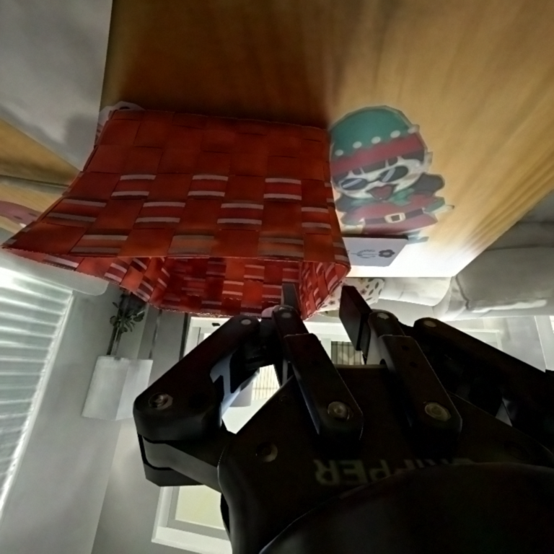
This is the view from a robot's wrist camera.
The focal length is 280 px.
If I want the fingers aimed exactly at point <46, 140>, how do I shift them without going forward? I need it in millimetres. left by 167, up by 92
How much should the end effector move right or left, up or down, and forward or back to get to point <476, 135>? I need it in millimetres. right by 83, up by 92, forward by 8
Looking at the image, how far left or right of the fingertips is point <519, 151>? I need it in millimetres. right by 113
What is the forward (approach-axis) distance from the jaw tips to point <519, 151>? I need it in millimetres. 13
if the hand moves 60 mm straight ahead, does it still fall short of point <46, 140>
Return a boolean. false
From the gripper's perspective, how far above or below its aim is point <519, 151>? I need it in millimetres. up by 84
